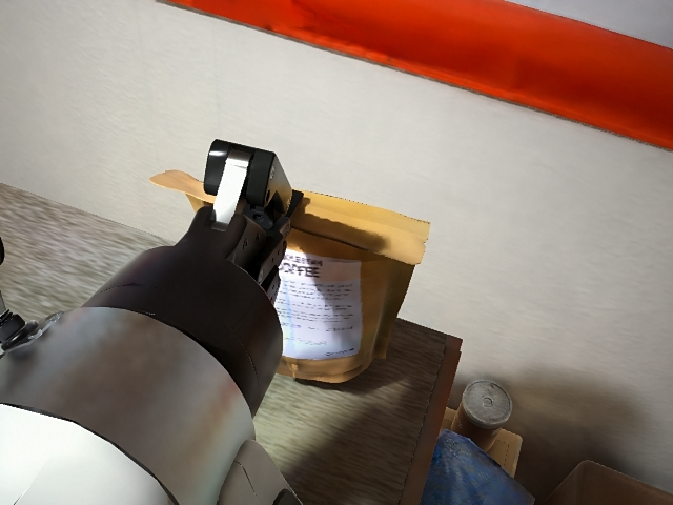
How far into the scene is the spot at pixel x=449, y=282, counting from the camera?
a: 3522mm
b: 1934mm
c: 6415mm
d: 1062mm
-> d: 1062mm
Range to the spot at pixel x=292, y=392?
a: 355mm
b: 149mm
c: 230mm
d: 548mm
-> d: 548mm
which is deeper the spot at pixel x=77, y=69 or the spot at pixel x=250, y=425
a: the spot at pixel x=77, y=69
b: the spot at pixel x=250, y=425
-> a: the spot at pixel x=77, y=69
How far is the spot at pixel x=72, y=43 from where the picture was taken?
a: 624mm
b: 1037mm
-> b: 1037mm
